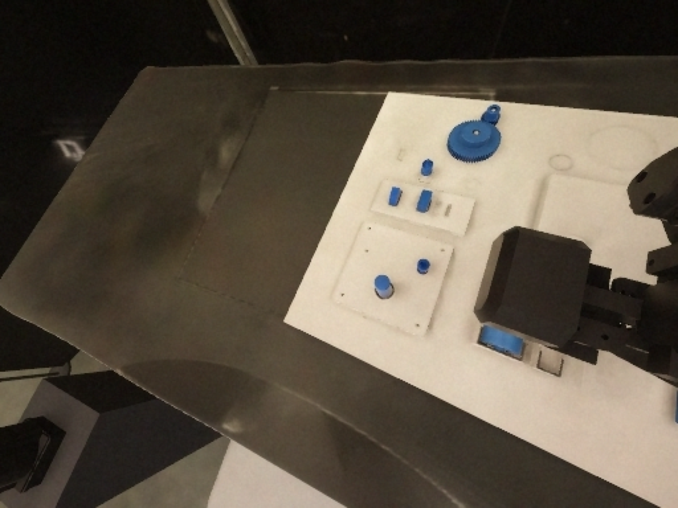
Now find how far the large blue gear at pixel (490, 142) is from pixel (435, 427). (Unit: centimetres) Just the number.
33.5
Depth of pixel (588, 143) from the viewer in centimetres? Just the number.
28.4
Not the pixel distance, the real one: how far is pixel (386, 311) from pixel (588, 143) in centimetres? Just the number.
31.3
what is distance of the large blue gear at pixel (490, 142) to the camera
(Unit: centimetres) Just the number.
30.3
What depth would a depth sensor at the camera report for pixel (386, 311) in centimetres? Just the number.
26.8
For pixel (245, 343) and pixel (543, 503), whose distance to the camera is larger?
pixel (245, 343)
